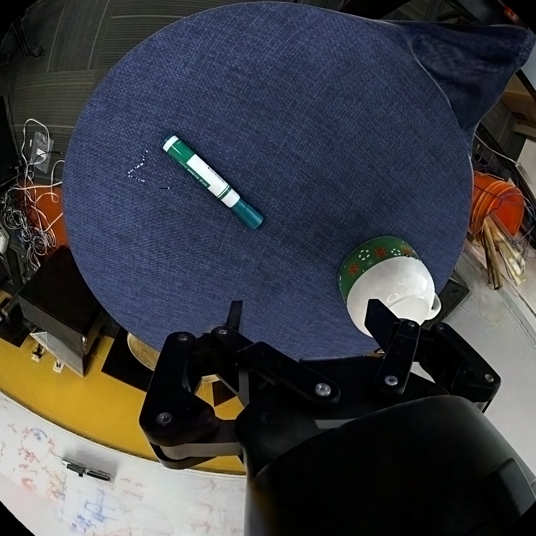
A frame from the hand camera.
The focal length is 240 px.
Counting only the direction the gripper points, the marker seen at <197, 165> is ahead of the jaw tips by 79 millimeters.
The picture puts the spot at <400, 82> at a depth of 172 millimeters.
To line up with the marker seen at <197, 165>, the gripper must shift left.
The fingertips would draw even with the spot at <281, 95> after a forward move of 70 millimeters.
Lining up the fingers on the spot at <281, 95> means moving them 11 millimeters to the left and 176 millimeters up.
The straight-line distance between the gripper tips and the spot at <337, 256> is 149 millimeters.
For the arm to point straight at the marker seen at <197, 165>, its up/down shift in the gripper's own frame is 109 millimeters up.
